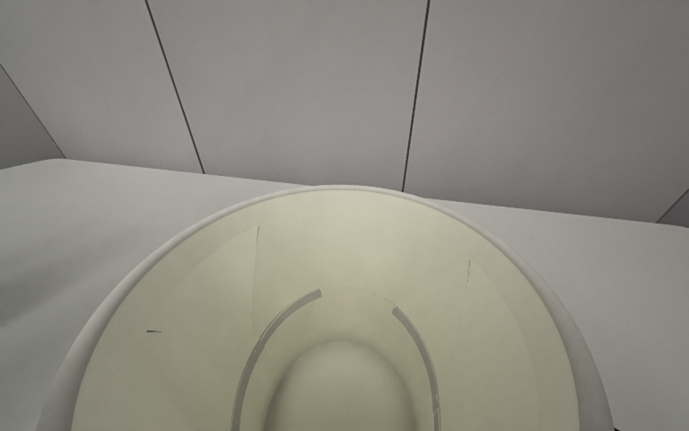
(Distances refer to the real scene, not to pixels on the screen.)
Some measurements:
A straight line from the spot at pixel (197, 132) to the spot at pixel (603, 40) would be 60.3 centimetres long.
distance from the spot at pixel (10, 224) to the spot at pixel (94, 149) is roughly 31.1 centimetres
Measured from the camera, the farther of the spot at pixel (94, 149) and the spot at pixel (528, 247) is the spot at pixel (94, 149).
The spot at pixel (603, 40) has a depth from the camera of 25.3 centimetres.
From the lens, the spot at pixel (437, 50) is about 29.7 centimetres away.
The spot at pixel (197, 132) lies at roughly 41.4 centimetres from the camera.
